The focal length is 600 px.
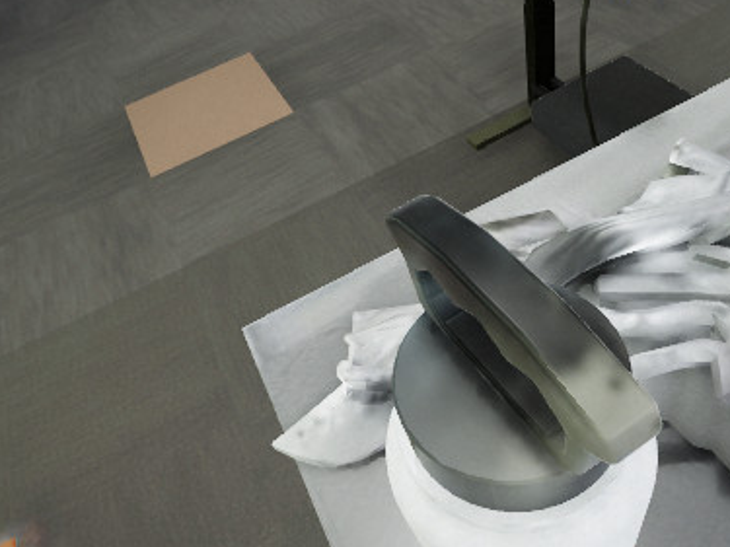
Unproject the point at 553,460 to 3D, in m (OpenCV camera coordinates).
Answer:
(0.047, 0.047, 0.144)

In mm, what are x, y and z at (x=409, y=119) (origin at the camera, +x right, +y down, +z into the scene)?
(177, -573, 2313)

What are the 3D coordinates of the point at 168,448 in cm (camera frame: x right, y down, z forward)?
(-51.1, 46.6, 162.7)

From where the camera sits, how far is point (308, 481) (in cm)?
41.6

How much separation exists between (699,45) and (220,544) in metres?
2.290

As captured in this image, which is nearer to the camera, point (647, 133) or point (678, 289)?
point (678, 289)

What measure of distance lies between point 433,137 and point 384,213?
399mm

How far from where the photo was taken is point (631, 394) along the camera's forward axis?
112 mm

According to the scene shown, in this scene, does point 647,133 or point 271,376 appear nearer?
point 271,376

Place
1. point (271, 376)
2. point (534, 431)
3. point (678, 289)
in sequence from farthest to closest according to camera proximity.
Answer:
point (271, 376) → point (678, 289) → point (534, 431)

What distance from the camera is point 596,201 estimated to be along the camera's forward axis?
0.516 metres

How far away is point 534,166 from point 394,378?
6.326 feet

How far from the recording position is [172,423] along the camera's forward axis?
66.06 inches

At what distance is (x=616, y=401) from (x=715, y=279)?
0.262 meters

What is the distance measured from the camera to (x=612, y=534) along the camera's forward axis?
6.44 inches

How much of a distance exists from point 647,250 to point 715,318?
0.206 ft

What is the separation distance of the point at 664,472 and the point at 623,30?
2.425 metres

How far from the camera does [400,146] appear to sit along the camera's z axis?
87.40 inches

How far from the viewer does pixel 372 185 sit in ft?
6.944

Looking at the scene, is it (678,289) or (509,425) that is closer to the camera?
(509,425)

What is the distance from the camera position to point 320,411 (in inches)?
17.21

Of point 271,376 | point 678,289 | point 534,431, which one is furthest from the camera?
point 271,376

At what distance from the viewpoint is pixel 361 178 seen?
7.084ft
